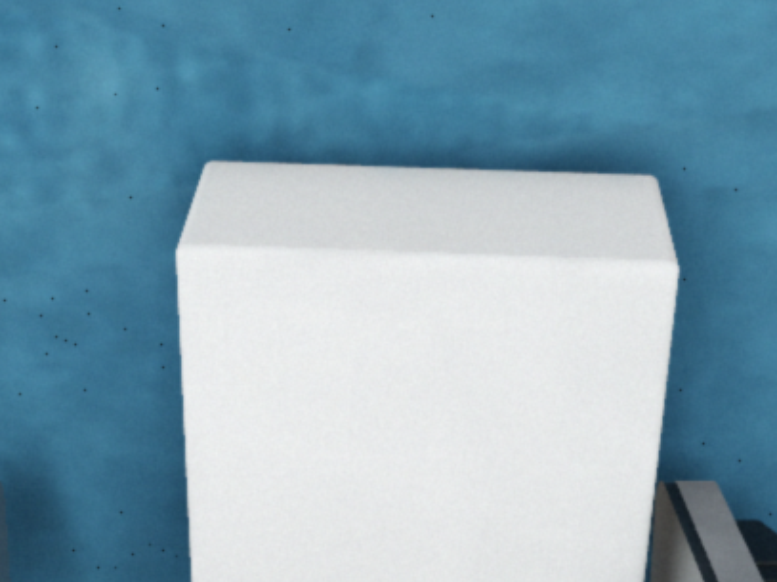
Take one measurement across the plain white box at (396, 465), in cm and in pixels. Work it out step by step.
Physical span ≈ 5.6 cm
Opposite edges: (187, 465), (656, 465)
Span in the image = 656 - 187 = 469 px
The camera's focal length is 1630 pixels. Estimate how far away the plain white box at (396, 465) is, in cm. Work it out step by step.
Distance = focal length × physical span / span in the image = 1630 × 5.6 / 469 = 19.5 cm
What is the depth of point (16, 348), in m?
0.218
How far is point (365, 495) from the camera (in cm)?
19.5
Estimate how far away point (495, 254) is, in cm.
18.0
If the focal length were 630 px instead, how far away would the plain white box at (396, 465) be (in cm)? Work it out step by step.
Distance = focal length × physical span / span in the image = 630 × 5.6 / 469 = 7.5 cm
